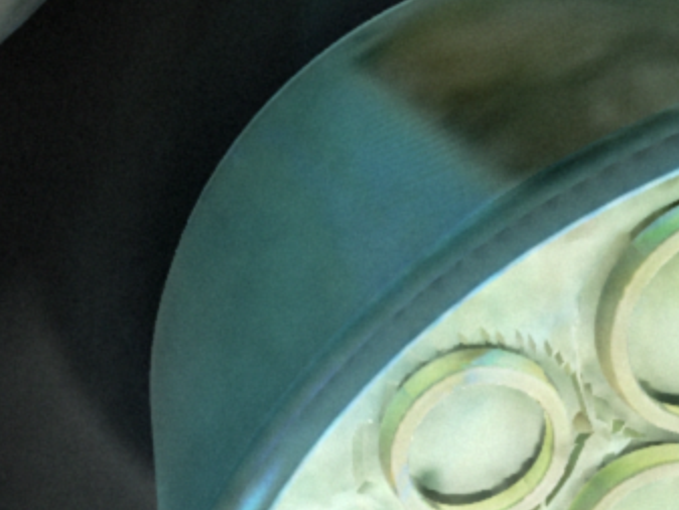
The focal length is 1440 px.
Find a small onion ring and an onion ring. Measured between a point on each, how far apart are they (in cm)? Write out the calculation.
Small onion ring: pixel (405, 424), depth ~ 23.2 cm
Onion ring: pixel (591, 494), depth ~ 24.7 cm
Gap across the image ~ 3.6 cm
Depth gap = 24.7 - 23.2 = 1.5 cm
Distance = sqrt(gap across the image**2 + depth gap**2) = sqrt(3.6**2 + 1.5**2) = 3.9 cm
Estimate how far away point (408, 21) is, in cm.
21.7
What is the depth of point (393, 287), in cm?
14.3
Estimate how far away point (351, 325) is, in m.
0.14
